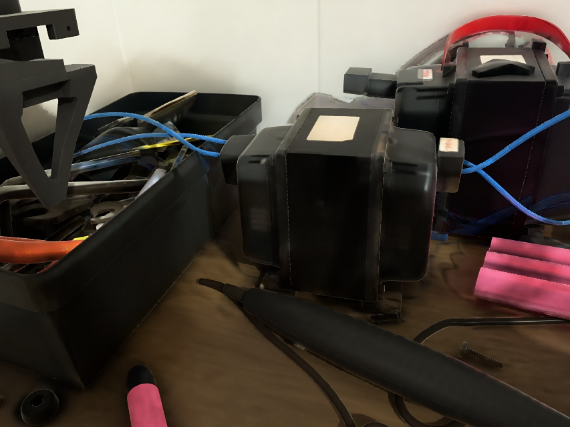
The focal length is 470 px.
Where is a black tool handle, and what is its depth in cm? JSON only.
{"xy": [458, 402], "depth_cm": 23.1}
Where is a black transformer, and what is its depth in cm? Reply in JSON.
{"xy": [304, 208], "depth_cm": 31.5}
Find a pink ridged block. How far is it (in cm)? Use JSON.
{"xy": [507, 265], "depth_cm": 33.7}
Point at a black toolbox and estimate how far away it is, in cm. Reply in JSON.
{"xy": [59, 343], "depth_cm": 27.9}
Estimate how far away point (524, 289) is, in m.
0.312
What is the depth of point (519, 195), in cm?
36.1
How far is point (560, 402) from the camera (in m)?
0.262
